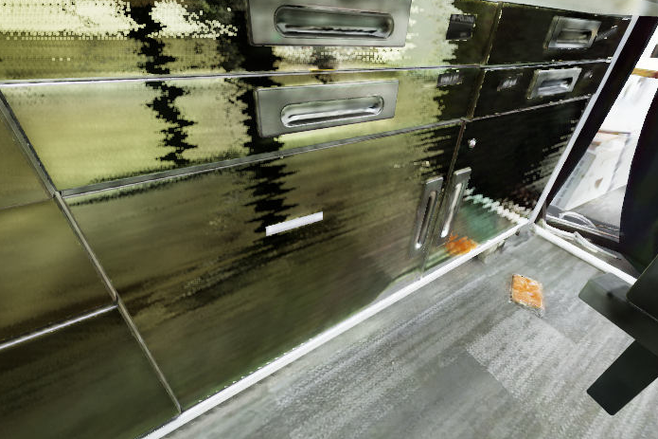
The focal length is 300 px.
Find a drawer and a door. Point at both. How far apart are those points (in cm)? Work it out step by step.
Drawer: pixel (87, 129), depth: about 24.9 cm
Door: pixel (500, 169), depth: about 74.4 cm
Gap in the image plane: about 59.1 cm
Depth gap = 74.4 - 24.9 = 49.5 cm
Total distance = sqrt(gap in the image plane^2 + depth gap^2) = sqrt(59.1^2 + 49.5^2) = 77.1 cm
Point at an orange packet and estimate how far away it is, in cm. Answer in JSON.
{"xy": [523, 287], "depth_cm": 104.3}
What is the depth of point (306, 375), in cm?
75.9
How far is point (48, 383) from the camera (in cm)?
34.0
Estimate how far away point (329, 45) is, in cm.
32.7
